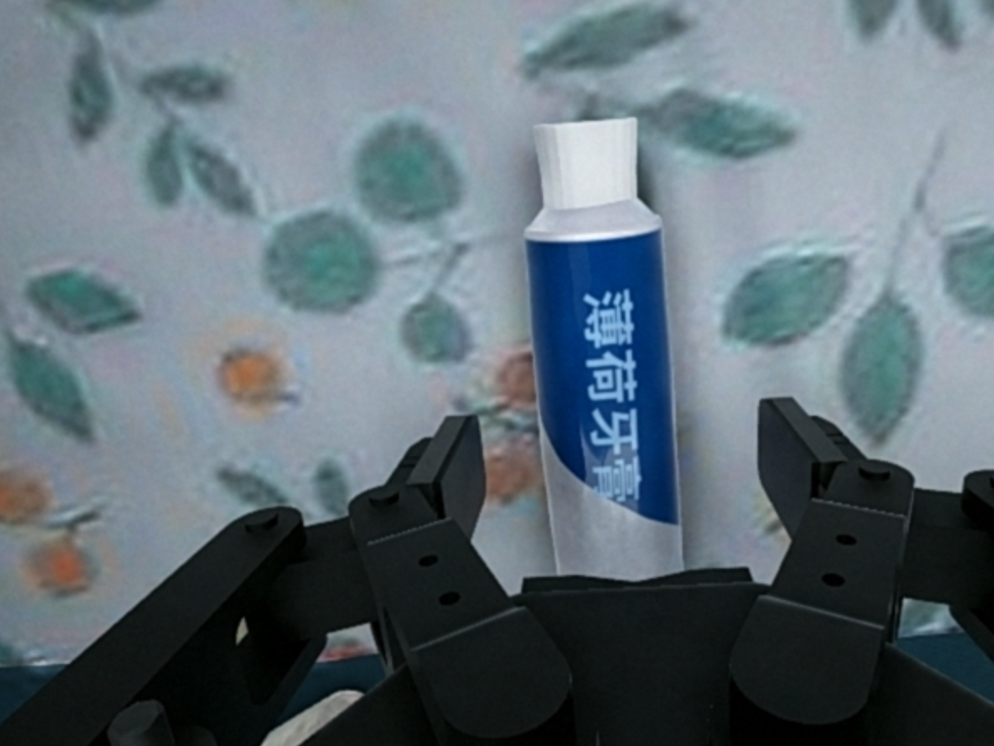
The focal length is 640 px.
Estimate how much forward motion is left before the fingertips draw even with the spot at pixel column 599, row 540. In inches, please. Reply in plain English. Measured along the approach axis, the fingertips are short of the spot at pixel column 599, row 540 by 1.0 in.
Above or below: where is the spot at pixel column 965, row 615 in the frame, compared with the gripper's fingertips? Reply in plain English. In the frame, the spot at pixel column 965, row 615 is below the gripper's fingertips.
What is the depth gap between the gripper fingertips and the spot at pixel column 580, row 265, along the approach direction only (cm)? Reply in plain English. Measured along the approach axis, the fingertips are short of the spot at pixel column 580, row 265 by 1.6 cm.
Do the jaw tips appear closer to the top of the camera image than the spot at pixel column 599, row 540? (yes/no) Yes.
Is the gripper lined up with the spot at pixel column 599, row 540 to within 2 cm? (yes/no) No
